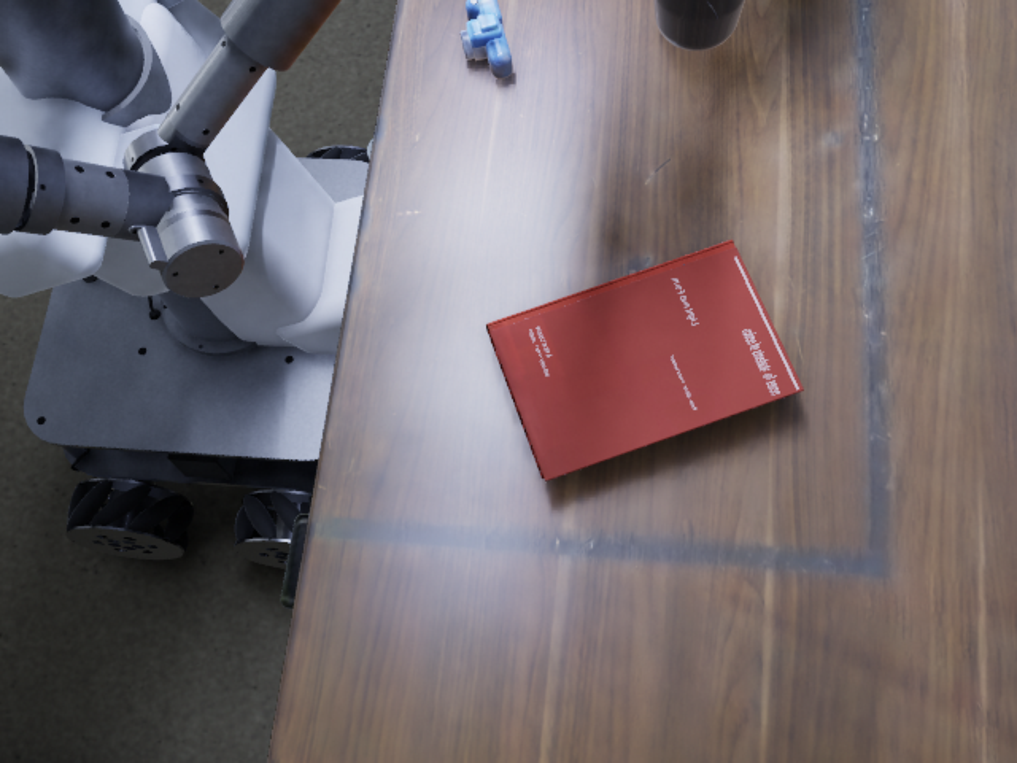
the red book near <563, 371> longest dimension: 23.7 centimeters
the red book near <563, 371> distance from viewpoint: 111.0 centimeters
